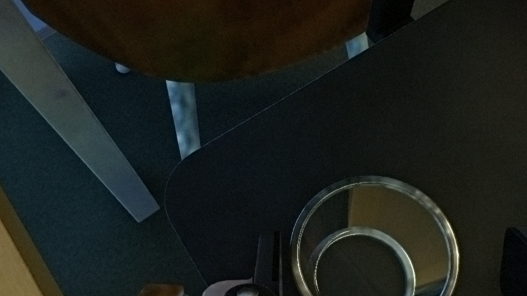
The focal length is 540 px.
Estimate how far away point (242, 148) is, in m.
0.22
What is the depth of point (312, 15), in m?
0.47
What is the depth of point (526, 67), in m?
0.22
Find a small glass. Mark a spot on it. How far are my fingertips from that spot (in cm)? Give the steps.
Where the fingertips would meet: pixel (388, 248), depth: about 16.9 cm
Small glass: pixel (390, 233), depth: about 18.8 cm
Ahead = object depth - fingertip depth = 18.8 - 16.9 = 1.9 cm
Right of the fingertips: about 0.5 cm
Down from the fingertips: about -0.3 cm
Straight-line distance = sqrt(ahead^2 + right^2 + down^2) = sqrt(1.9^2 + 0.5^2 + (-0.3)^2) = 2.0 cm
